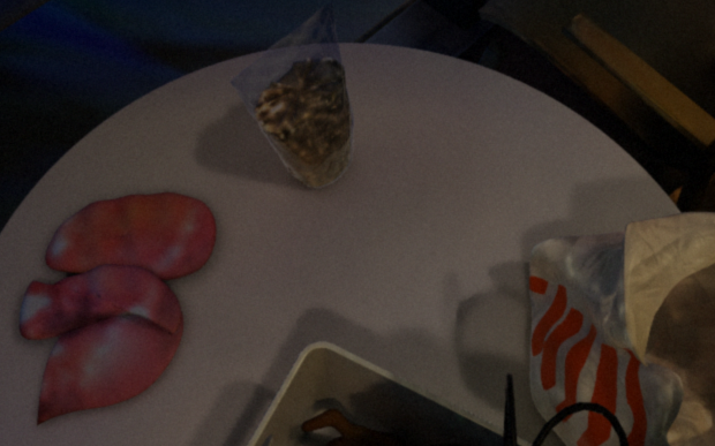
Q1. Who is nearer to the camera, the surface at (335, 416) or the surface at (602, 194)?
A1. the surface at (335, 416)

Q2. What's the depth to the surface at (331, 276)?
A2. approx. 41.2 inches

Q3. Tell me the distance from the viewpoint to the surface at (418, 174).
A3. approx. 44.2 inches

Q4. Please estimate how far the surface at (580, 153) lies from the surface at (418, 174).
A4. approx. 9.5 inches

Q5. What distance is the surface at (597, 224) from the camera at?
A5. approx. 43.5 inches

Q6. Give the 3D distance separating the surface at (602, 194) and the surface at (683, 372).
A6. approx. 10.5 inches

